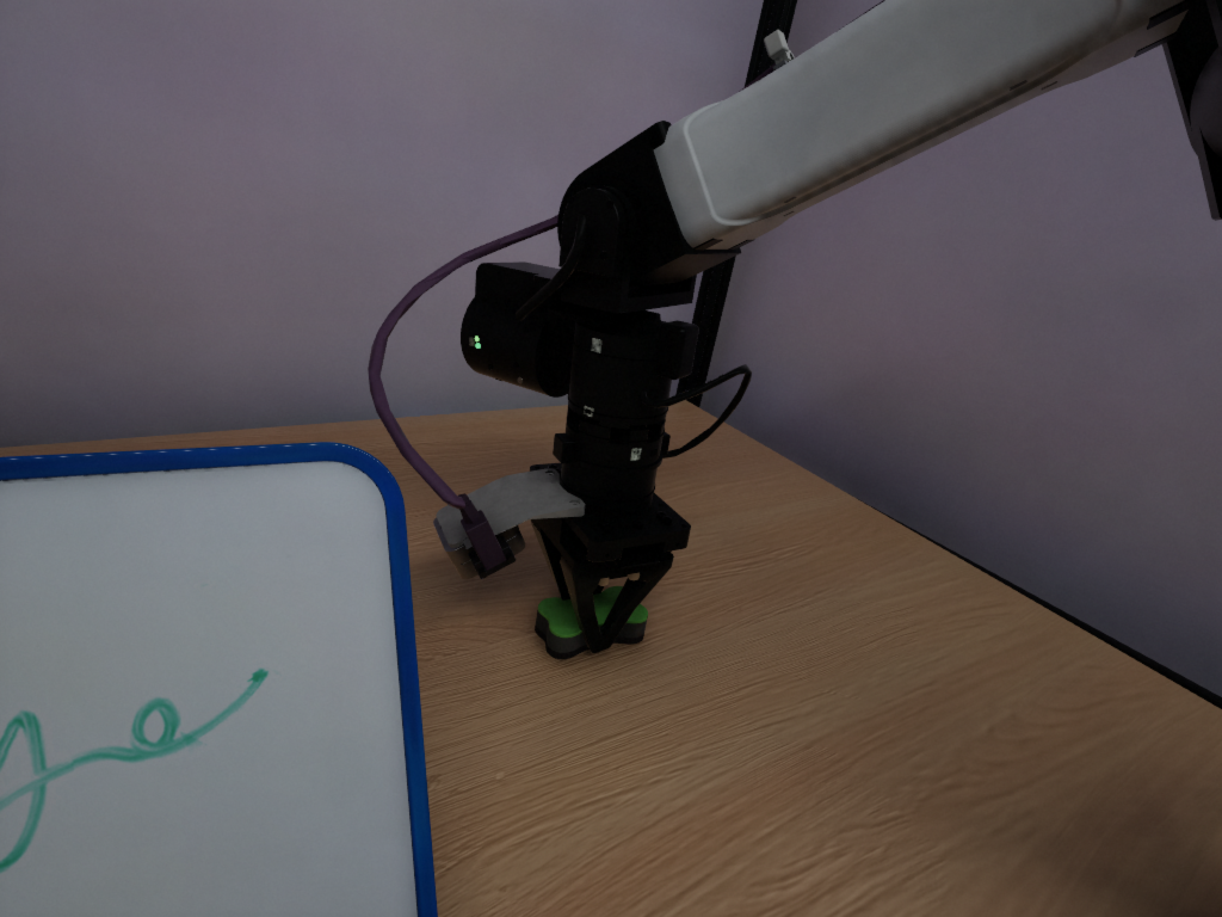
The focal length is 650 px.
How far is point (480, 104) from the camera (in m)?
0.666
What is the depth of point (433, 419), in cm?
72.7
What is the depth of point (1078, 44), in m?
0.213
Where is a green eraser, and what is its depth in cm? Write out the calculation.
Location: (555, 626)
Endpoints: (546, 598), (569, 658)
Size in the image = √((569 − 546)² + (658 − 598)²) = 64 px
Physical size ≈ 4.3 cm
Depth = focal length × physical size ÷ size in the image = 650 × 4.3 ÷ 64 = 43.7 cm
